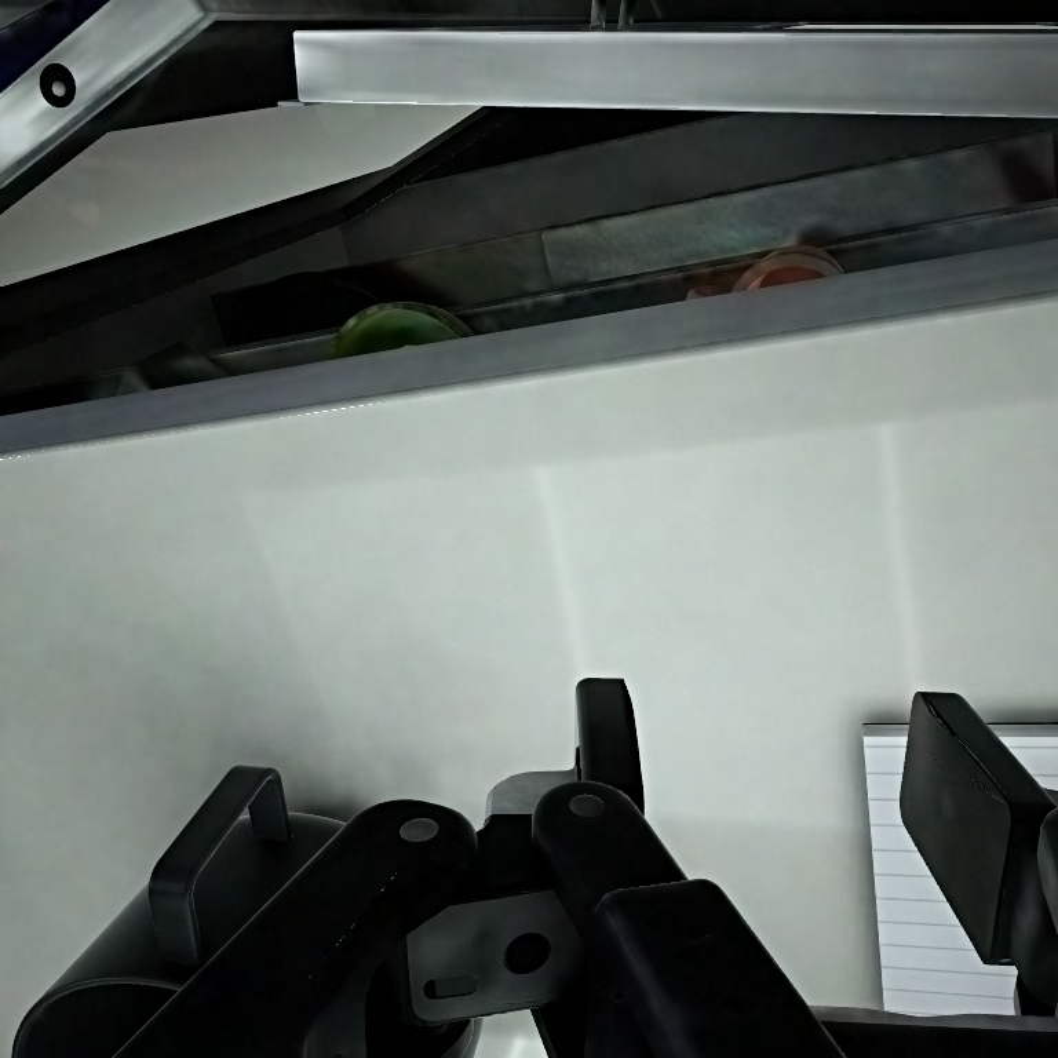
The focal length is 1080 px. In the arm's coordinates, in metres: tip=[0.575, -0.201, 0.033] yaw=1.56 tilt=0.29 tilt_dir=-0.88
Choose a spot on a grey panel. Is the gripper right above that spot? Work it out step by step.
Grey panel: pixel (942, 79)
Going straight down, the gripper lands at: (795, 474)
Error right in the picture: about 0.023 m
Error up in the picture: about 0.087 m
Picture right, in the arm's axes = (cos(yaw), sin(yaw)) = (cos(1.56), sin(1.56)) = (0.011, 1.000)
Picture up, in the arm's axes = (-sin(yaw), cos(yaw)) = (-1.000, 0.011)
Move = error right * picture right + error up * picture up = 0.023 * (0.011, 1.000) + 0.087 * (-1.000, 0.011) = (-0.087, 0.024) m
Goal = tip + move = (0.575, -0.201) + (-0.087, 0.024) = (0.488, -0.177) m
Length of the move = sqrt((-0.087)^2 + 0.024^2) = 0.090 m
Lined up (within 0.02 m)? 0.090 >= 0.02, so no
